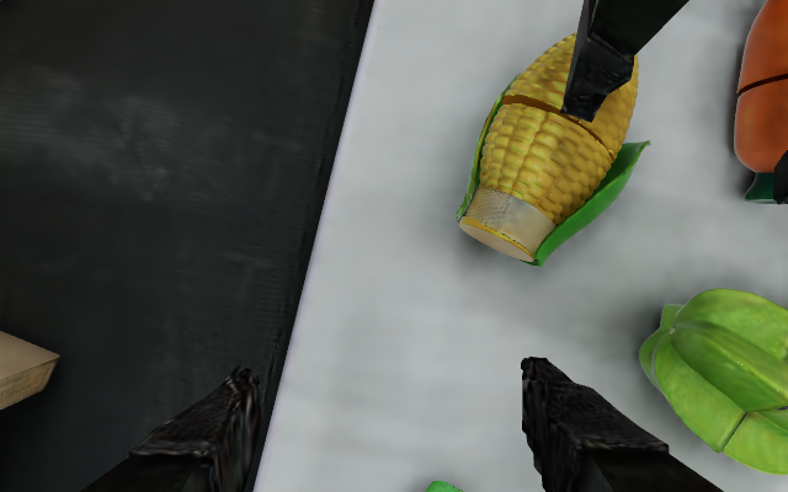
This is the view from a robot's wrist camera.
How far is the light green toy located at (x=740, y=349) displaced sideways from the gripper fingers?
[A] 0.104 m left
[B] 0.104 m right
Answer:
B
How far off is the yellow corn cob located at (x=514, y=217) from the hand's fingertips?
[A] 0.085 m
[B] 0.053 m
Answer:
A
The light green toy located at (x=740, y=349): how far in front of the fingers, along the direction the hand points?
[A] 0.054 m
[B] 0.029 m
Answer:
A
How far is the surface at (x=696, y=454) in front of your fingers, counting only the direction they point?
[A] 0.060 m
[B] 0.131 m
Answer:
A
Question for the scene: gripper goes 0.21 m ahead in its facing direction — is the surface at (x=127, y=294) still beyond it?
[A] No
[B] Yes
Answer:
A
